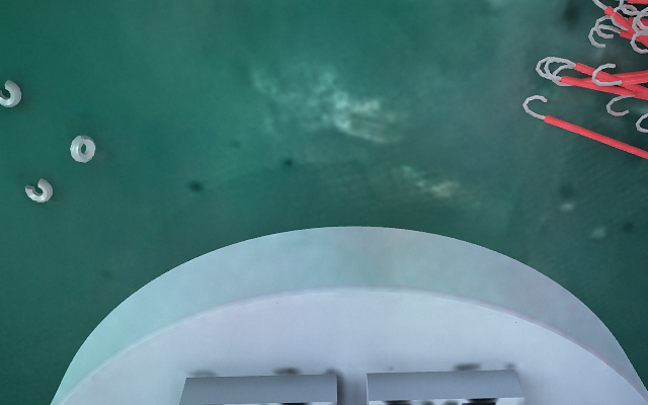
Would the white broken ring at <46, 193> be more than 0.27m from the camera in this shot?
nope
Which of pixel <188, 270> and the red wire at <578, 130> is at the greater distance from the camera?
the red wire at <578, 130>
